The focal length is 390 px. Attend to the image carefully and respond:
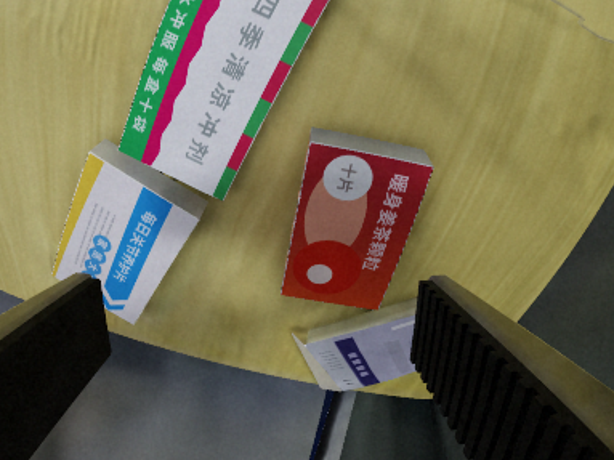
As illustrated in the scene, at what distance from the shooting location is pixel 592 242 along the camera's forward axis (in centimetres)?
25.2

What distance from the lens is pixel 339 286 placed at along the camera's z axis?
244 mm

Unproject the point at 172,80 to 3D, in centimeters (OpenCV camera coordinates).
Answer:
(-6.9, -7.7, 18.2)

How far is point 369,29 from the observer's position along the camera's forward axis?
0.178 m

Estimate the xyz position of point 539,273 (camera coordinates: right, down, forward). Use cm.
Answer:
(17.8, 3.4, 26.2)

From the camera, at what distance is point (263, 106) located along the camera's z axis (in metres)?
0.190

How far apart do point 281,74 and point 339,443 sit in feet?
1.005

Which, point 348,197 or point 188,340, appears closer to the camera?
point 348,197

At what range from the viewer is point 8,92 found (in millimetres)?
198

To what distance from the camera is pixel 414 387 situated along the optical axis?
346mm

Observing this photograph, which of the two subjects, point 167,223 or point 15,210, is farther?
point 15,210

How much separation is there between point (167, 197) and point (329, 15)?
0.446 ft

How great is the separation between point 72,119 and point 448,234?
254 millimetres

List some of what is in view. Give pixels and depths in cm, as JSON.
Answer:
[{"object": "white packet", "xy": [379, 350], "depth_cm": 28.1}]

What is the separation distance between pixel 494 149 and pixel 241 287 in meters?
0.195

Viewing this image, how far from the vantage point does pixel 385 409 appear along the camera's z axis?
0.408 m

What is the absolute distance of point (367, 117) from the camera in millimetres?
206

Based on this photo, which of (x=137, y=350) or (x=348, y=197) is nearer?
(x=348, y=197)
